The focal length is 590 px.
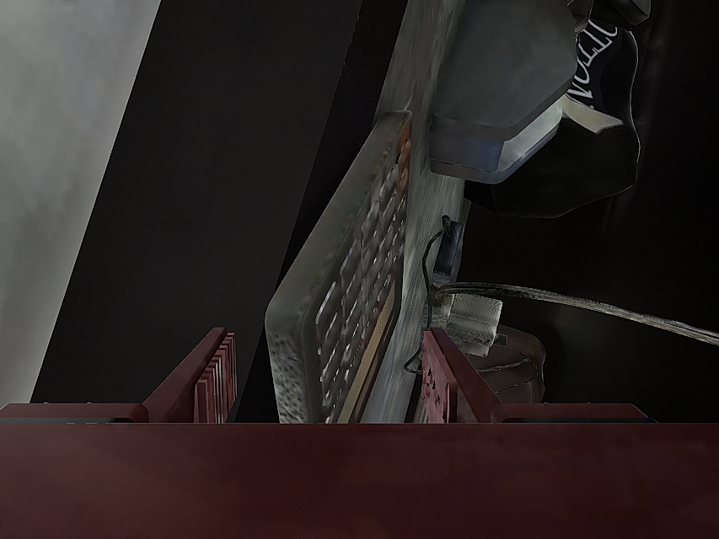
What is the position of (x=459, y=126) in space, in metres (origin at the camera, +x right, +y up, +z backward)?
(0.061, 0.087, -0.365)

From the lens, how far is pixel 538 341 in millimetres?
772

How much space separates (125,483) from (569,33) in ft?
1.311

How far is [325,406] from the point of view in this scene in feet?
0.688

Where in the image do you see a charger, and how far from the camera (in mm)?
(490, 315), 639 mm

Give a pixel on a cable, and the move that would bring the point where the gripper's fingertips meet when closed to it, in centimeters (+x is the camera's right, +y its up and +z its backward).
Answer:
[700, 331], offset (31.2, -2.6, -35.3)

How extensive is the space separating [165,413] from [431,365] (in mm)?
74

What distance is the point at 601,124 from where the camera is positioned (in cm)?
72.9

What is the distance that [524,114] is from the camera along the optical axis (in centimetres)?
36.0

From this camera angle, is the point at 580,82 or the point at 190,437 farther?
the point at 580,82

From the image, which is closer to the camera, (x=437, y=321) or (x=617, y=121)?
(x=437, y=321)

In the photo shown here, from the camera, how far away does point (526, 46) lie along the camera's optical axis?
38.8 cm

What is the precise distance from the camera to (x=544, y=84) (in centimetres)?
37.0

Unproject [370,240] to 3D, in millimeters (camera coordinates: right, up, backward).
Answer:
(4, 11, -218)

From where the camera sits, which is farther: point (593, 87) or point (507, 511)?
point (593, 87)

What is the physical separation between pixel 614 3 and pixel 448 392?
21.33 inches

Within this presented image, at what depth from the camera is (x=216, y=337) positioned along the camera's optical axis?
171 millimetres

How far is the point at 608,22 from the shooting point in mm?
573

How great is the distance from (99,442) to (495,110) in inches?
12.82

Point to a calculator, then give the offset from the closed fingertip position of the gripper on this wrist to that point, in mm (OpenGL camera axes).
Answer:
(348, 296), offset (6, 20, -21)
